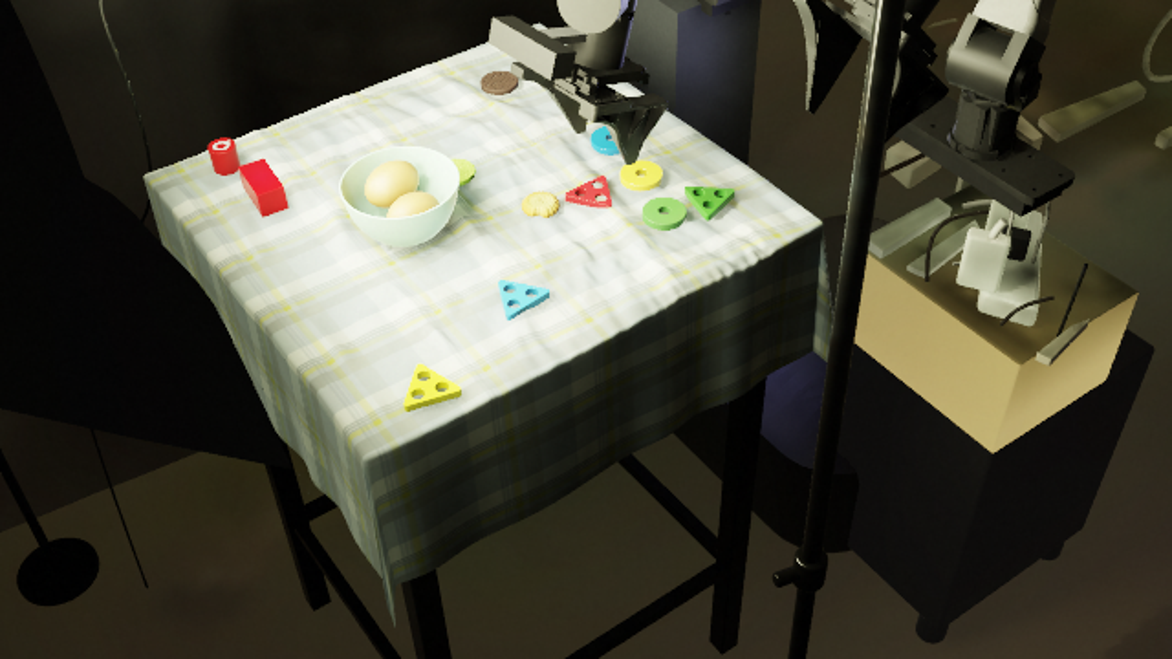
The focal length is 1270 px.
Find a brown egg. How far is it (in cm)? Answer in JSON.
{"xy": [387, 185], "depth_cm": 125.6}
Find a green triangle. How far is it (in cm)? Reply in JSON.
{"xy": [705, 194], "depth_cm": 130.2}
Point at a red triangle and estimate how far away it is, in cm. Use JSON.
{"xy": [583, 200], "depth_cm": 130.1}
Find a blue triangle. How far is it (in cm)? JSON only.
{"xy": [506, 284], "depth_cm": 120.8}
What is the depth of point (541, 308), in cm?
119.6
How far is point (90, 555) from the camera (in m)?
1.951
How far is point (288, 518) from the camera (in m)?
1.733
